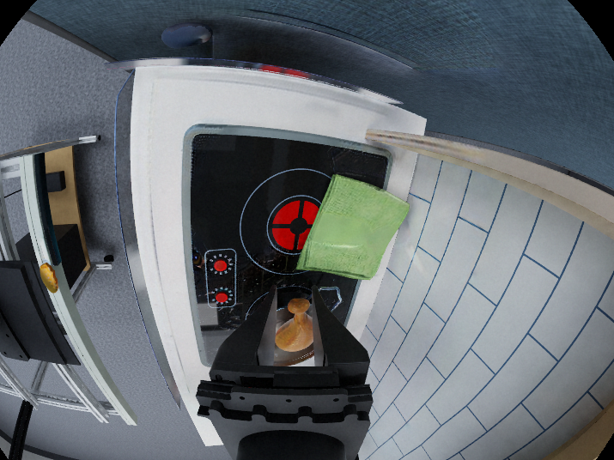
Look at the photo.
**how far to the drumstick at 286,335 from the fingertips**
~89 mm

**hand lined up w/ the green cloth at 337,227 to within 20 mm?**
no

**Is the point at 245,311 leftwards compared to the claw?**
yes

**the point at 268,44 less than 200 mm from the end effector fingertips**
no

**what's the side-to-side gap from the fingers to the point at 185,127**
left by 84 mm

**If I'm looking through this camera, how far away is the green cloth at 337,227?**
~237 mm

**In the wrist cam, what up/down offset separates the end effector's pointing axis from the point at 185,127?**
up by 124 mm

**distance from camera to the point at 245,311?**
~258 mm

